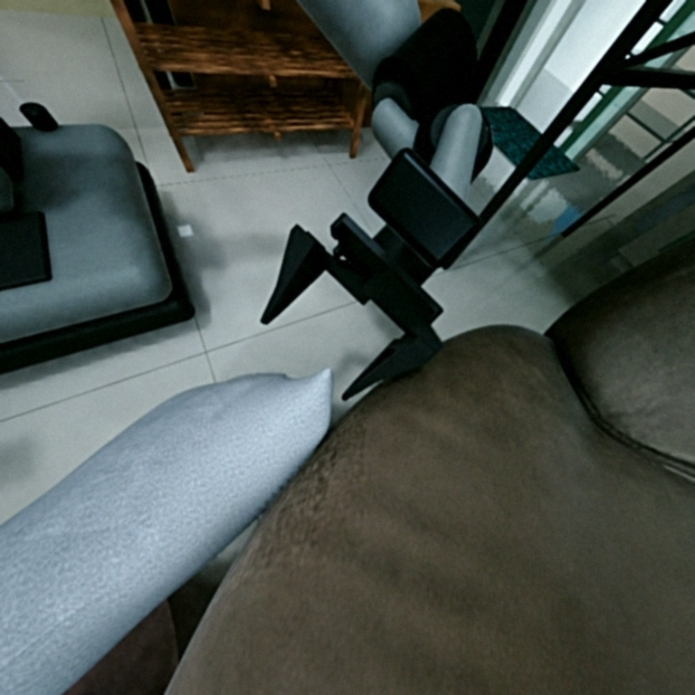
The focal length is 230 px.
What is the depth value of point (417, 686)? I need it in inches. Answer: 3.7
I want to know how far the grey pillow at (217, 461) is from the camera. I need it in inches. Answer: 5.7
depth of point (249, 50) relative to point (9, 231), how much more
I need it in inches. Answer: 12.0
Find the real distance, not the image one, between the grey pillow at (217, 461) and point (417, 686). I need it in inches. Answer: 5.6
Compute the norm of the vector from point (121, 353) to point (16, 226). I need it in inches. Answer: 10.1
What distance is point (16, 226) from the camera at? I need it in inches. Answer: 14.5
Which has more distance from the camera: point (225, 429) or point (121, 353)? Answer: point (121, 353)
So how far is point (225, 429) from point (249, 50)? I need it in inches. Answer: 42.8
